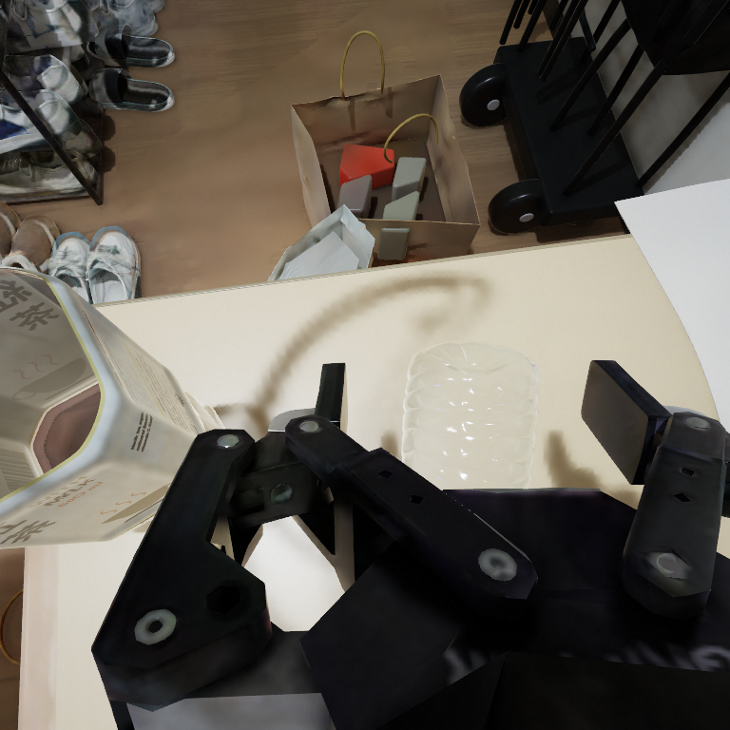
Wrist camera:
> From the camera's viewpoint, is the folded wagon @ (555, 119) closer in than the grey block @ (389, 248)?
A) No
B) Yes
A
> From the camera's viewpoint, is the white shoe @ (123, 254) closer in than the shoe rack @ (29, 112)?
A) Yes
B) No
B
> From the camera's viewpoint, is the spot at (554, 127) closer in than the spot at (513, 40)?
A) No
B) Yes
B
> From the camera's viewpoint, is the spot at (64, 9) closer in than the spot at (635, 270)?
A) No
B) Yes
A
